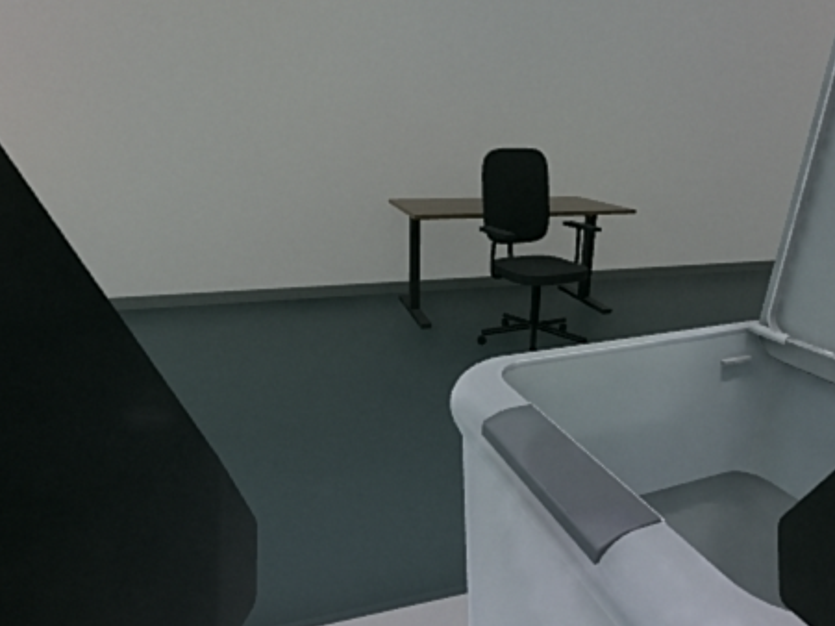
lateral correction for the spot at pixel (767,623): right
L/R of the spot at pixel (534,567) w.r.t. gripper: right
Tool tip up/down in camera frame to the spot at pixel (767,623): down
